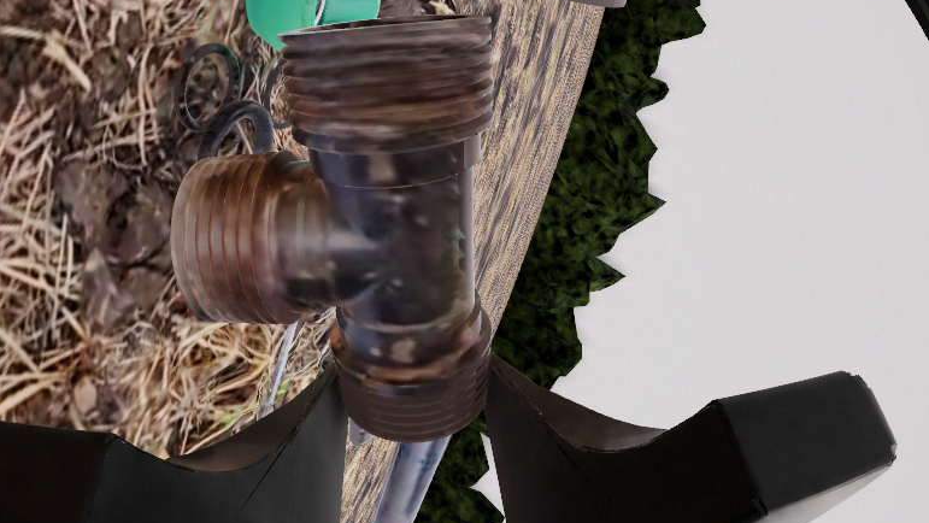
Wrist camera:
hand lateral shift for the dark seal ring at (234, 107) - 78 mm to the left
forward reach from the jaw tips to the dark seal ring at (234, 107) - 127 mm
